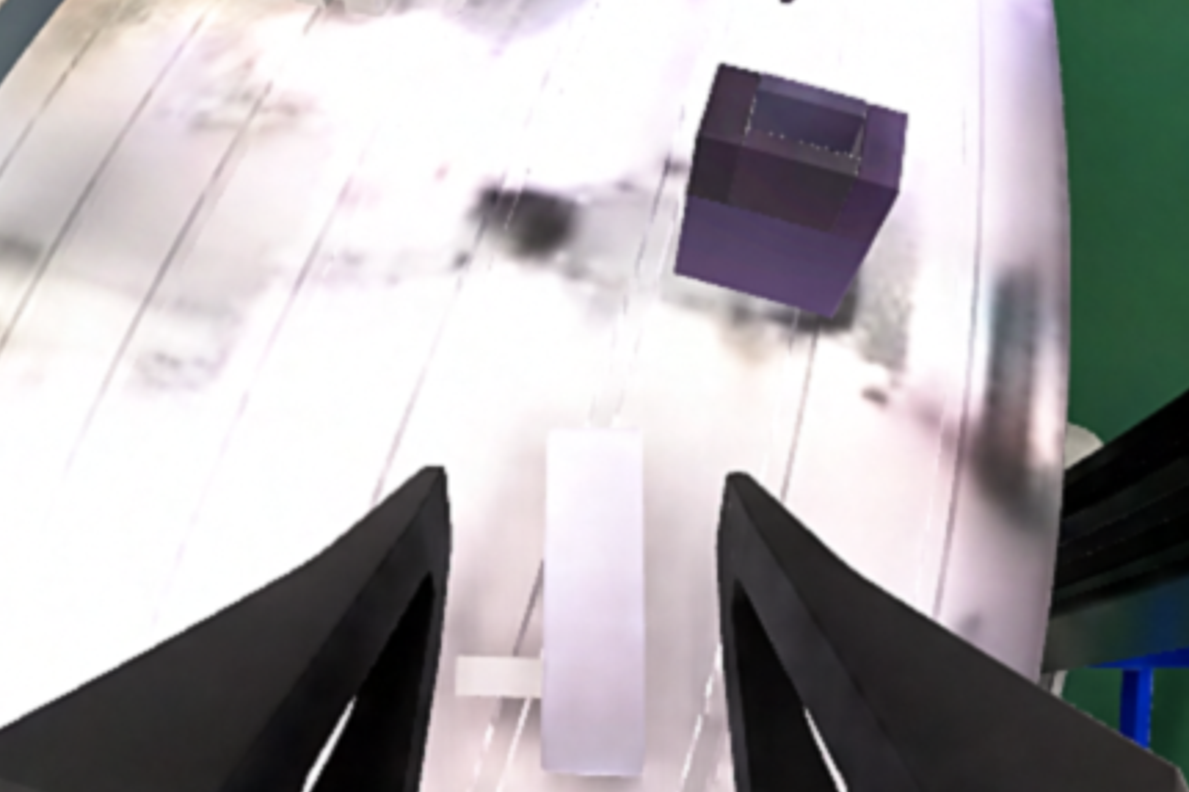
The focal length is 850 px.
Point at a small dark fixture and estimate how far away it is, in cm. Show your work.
Location: (801, 186)
Edges: (692, 165), (885, 219)
Apparent size = √((885 - 692)² + (219 - 165)²) = 200 px
True size ≈ 3.6 cm
Distance = focal length × true size / apparent size = 850 × 3.6 / 200 = 15.3 cm
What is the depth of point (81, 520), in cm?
15.8
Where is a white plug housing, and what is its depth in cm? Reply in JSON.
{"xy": [608, 680], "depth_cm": 11.1}
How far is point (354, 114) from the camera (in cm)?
20.8
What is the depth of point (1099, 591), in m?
0.39
